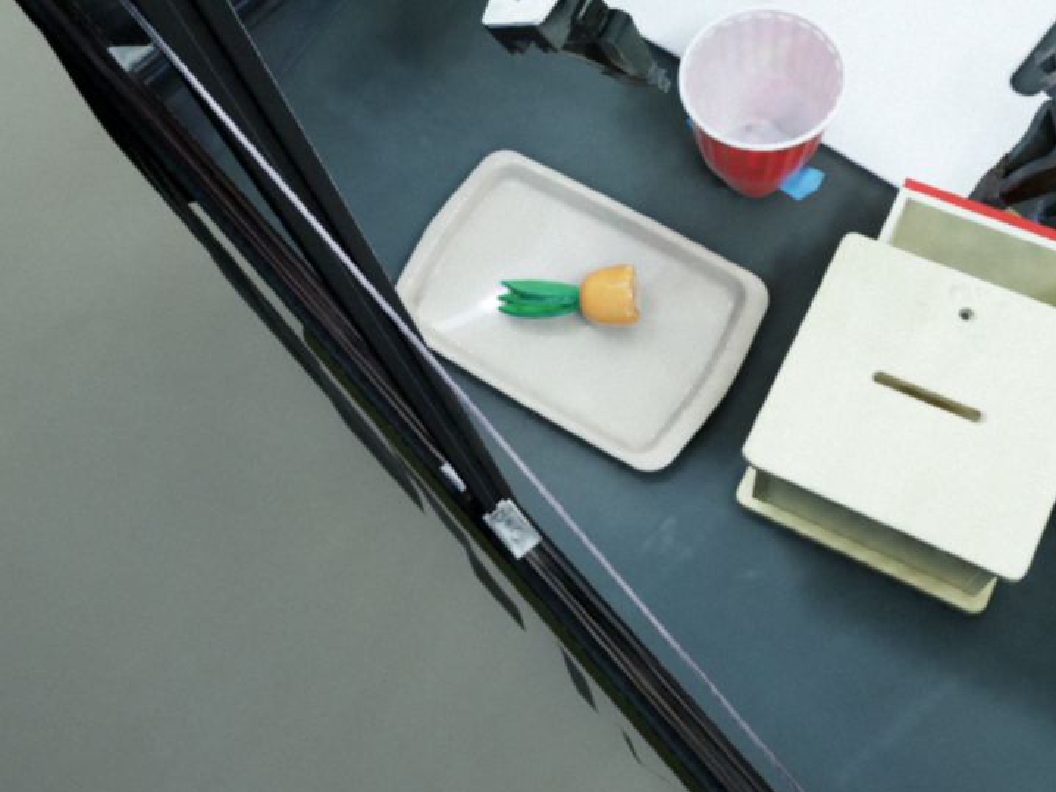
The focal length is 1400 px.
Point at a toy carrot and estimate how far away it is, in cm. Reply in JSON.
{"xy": [602, 290], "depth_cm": 89.7}
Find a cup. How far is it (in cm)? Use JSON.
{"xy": [749, 74], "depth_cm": 92.4}
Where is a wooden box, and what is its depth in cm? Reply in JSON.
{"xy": [946, 432], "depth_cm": 74.6}
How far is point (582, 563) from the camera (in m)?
0.875
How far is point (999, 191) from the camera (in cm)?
81.3
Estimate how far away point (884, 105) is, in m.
0.934
